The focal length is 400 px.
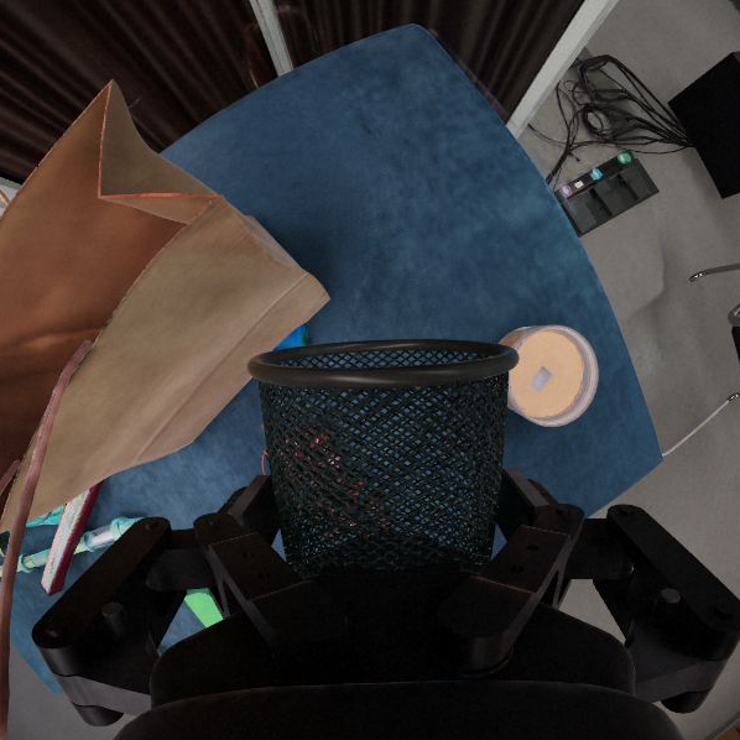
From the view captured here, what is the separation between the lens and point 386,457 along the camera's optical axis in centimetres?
9.4

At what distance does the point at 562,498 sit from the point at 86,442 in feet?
1.390

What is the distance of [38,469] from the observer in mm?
66

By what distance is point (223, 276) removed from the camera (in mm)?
158

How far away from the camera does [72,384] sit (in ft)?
0.409

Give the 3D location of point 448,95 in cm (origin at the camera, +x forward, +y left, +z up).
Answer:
(34.8, -8.3, 29.1)

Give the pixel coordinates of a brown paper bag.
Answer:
(150, 309)

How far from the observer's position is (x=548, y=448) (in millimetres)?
374

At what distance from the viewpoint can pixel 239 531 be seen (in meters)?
0.095

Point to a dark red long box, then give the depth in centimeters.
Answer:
(77,519), 35.9 centimeters

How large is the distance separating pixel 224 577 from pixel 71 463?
15.6 centimetres

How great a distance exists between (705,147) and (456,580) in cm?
174.3

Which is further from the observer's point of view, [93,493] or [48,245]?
[93,493]

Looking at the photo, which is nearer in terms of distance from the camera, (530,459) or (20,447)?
(20,447)

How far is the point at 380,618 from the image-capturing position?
0.207 ft

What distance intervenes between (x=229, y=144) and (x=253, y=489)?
0.380m

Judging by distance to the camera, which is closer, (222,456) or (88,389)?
(88,389)

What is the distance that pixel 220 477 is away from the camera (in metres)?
0.386

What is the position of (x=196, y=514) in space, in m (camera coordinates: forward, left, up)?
(0.391, 0.192, -0.159)

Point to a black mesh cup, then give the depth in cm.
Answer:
(437, 375), 8.9 cm
